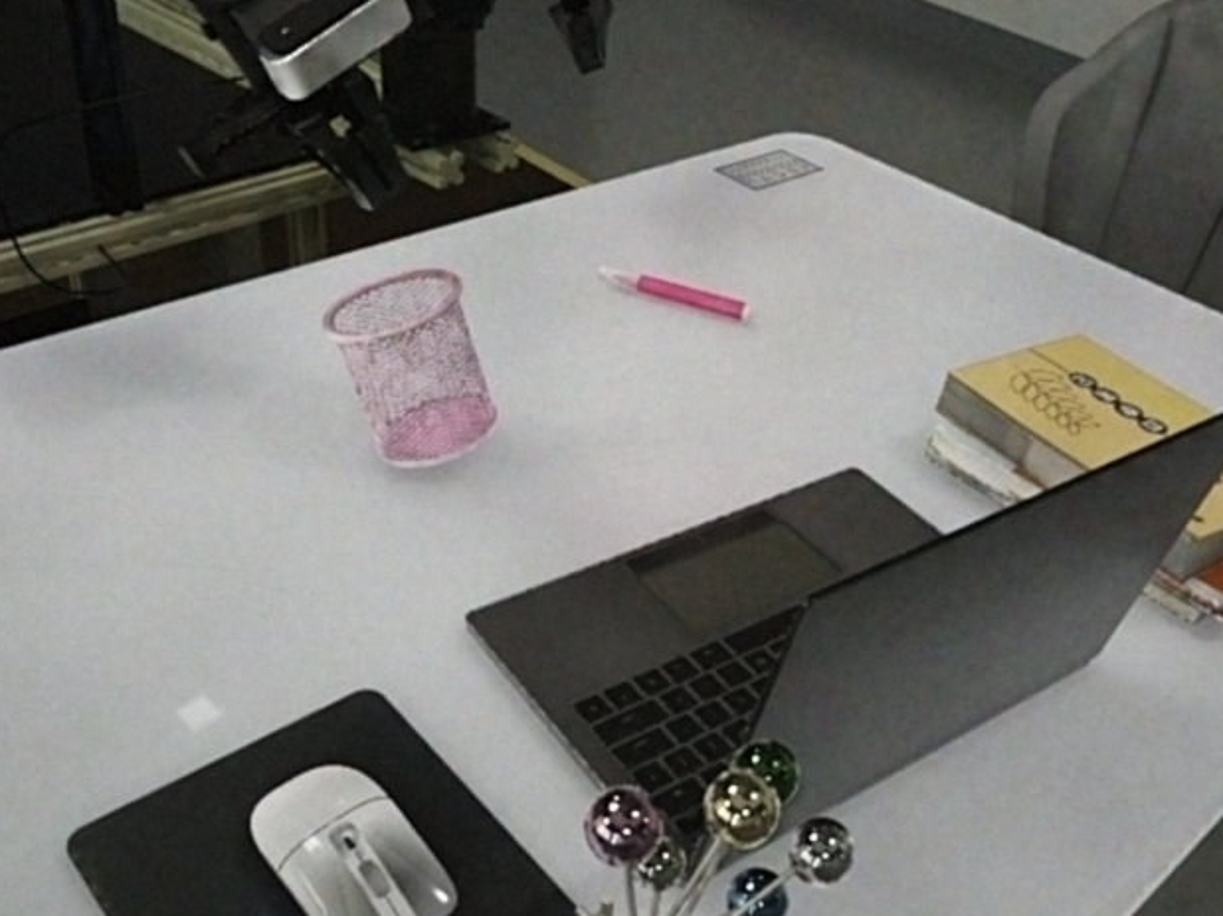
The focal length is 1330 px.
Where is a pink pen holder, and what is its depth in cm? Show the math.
Position in the image: (444, 432)
Edges: (382, 277), (443, 460)
Span in pixels = sqrt((443 - 382)**2 + (460 - 277)**2) = 193 px
True span ~ 12.5 cm
Depth = focal length * true span / span in pixels = 1330 * 12.5 / 193 = 86.1 cm
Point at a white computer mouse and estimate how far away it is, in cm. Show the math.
Position in the image: (345, 865)
Edges: (297, 901), (405, 821)
Span in pixels = sqrt((405 - 297)**2 + (901 - 821)**2) = 134 px
True span ~ 5.4 cm
Depth = focal length * true span / span in pixels = 1330 * 5.4 / 134 = 53.6 cm
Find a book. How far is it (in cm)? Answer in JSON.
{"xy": [1222, 586], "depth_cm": 77.9}
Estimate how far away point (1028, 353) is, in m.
0.922
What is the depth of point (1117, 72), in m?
1.553
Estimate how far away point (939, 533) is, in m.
0.832
